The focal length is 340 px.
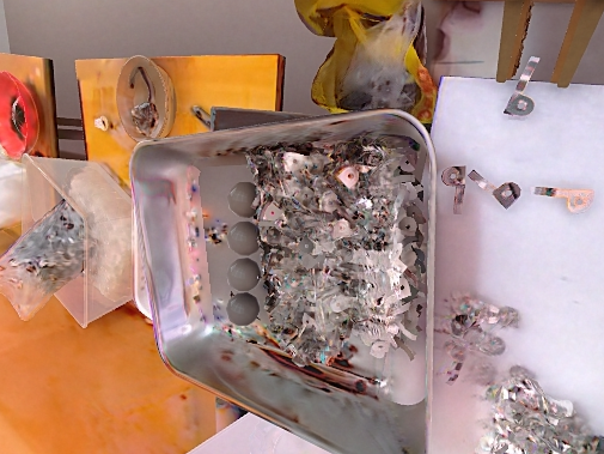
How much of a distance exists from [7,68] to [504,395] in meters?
1.37

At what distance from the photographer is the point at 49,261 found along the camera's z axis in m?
0.78

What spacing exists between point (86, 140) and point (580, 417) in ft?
3.38

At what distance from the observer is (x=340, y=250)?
0.727 feet

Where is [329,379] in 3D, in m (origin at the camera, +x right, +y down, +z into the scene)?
(0.023, 0.117, 0.260)

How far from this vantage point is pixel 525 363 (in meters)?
0.18

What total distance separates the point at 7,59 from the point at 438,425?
1348 millimetres

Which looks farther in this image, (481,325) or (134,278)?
(134,278)

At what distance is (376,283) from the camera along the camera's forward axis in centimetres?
19.5

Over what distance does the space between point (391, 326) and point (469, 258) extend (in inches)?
2.30

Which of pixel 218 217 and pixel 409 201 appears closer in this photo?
pixel 409 201

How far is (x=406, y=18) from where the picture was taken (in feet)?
2.39

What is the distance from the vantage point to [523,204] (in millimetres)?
165

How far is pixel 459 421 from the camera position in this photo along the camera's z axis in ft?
0.67

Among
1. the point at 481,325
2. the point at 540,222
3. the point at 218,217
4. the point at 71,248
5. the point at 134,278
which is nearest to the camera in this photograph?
the point at 540,222

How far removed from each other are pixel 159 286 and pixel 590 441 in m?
0.31

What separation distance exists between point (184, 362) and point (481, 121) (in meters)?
0.30

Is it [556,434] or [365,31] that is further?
[365,31]

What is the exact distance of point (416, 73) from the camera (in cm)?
78.4

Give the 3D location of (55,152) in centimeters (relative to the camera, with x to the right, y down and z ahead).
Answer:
(-65.8, -19.8, 97.8)

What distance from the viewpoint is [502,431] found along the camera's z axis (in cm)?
18.8

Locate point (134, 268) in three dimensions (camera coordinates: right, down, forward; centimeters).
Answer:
(-32.8, 8.5, 70.5)

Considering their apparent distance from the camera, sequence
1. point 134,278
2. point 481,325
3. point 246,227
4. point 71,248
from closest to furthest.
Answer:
point 481,325 < point 246,227 < point 134,278 < point 71,248
